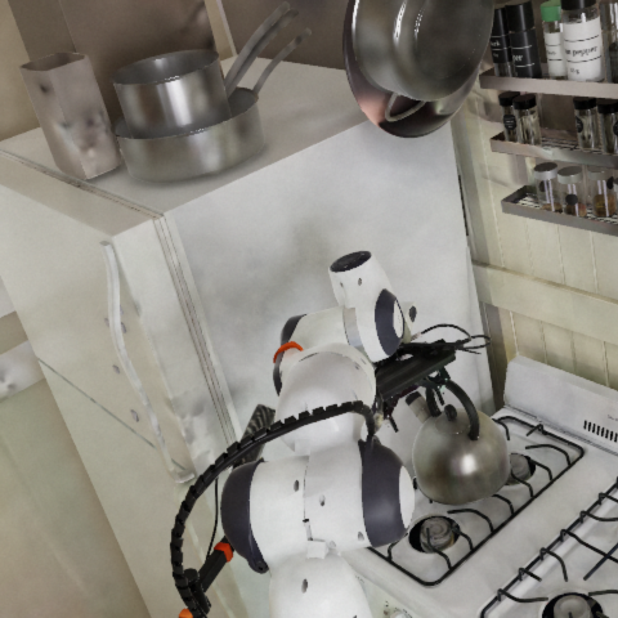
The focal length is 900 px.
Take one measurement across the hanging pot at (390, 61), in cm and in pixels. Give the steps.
Actual size ≈ 21.1 cm
Edge pixels: (356, 60), (481, 60)
Size in pixels = 481 - 356 = 125 px
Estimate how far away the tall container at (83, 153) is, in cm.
159.8
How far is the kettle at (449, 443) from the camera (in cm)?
175.1
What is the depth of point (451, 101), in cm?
161.6
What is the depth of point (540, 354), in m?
2.046
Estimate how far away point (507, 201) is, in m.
1.782
